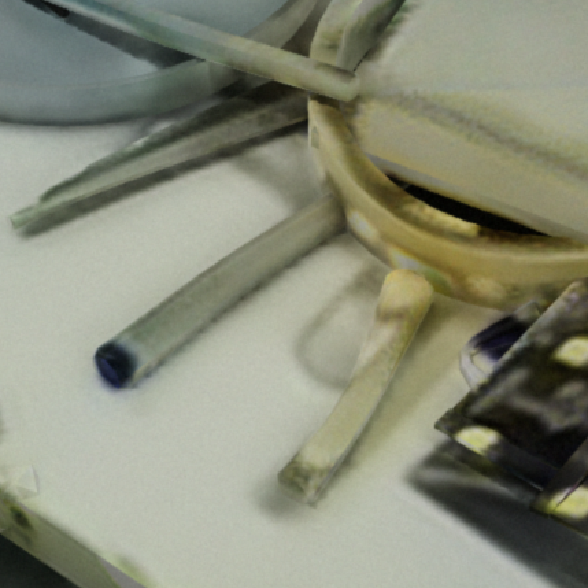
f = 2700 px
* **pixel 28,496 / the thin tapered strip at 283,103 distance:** 9.6 cm
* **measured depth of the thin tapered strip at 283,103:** 50.1 cm
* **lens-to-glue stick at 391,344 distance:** 46.2 cm
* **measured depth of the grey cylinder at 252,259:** 47.6 cm
